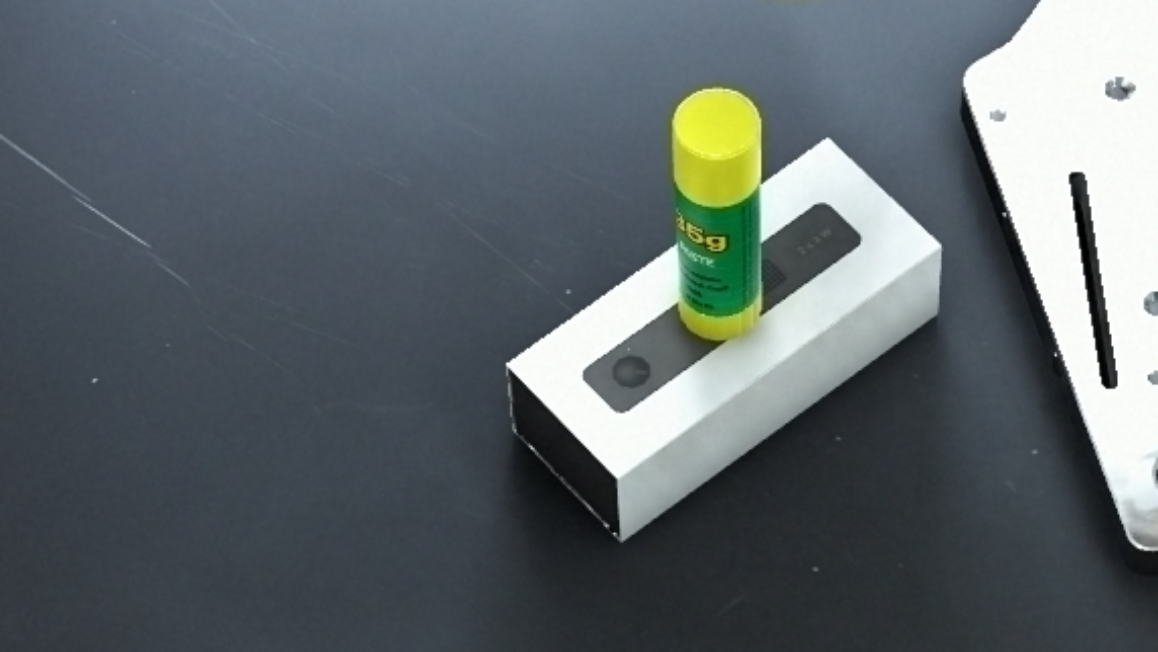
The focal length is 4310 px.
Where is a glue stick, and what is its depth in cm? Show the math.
Pixel: (713, 272)
Edges: (678, 261), (761, 258)
Apparent size = √((761 - 678)² + (261 - 258)²) = 83 px
True size ≈ 2.9 cm
Depth = focal length · true size / apparent size = 4310 · 2.9 / 83 = 150.6 cm
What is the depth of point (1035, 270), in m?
1.598
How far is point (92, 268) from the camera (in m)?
1.651
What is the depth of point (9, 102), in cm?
169.5
